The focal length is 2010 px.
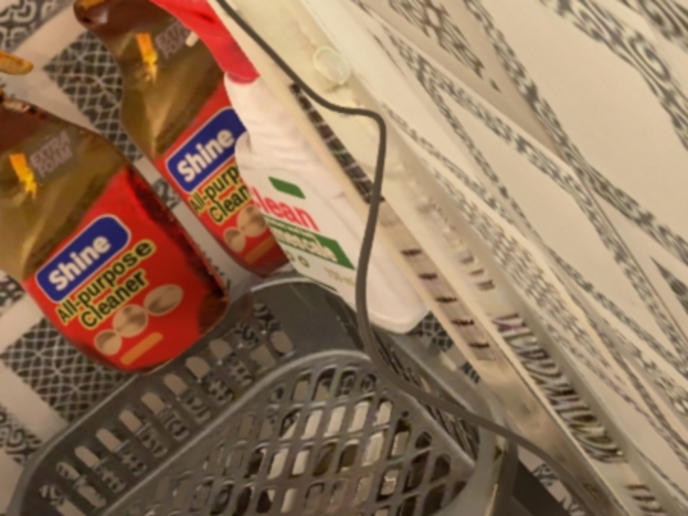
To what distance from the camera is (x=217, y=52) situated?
1.054 metres

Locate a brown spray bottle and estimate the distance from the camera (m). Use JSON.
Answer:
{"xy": [70, 179], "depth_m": 1.148}

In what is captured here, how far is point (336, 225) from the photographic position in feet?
3.624

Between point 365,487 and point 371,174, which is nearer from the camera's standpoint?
point 371,174

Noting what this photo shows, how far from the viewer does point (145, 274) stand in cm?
119.3

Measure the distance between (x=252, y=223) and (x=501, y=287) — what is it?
0.862ft

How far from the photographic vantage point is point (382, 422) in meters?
1.244

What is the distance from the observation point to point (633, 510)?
3.625 feet

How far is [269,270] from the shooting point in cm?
125.0

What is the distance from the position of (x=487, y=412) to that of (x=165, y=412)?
0.874 ft

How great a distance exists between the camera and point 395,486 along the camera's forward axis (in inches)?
46.61

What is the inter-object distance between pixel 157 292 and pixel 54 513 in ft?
0.586

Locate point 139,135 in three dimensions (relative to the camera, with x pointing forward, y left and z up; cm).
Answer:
(117.7, 12.0, 7.2)

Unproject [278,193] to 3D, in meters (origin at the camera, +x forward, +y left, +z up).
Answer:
(1.112, 0.036, 0.036)

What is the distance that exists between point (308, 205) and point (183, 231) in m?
0.132

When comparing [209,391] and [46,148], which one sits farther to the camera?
[209,391]

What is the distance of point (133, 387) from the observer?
1.271 meters

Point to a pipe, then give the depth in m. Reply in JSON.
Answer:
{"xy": [575, 406], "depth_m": 1.045}

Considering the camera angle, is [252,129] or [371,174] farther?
[252,129]
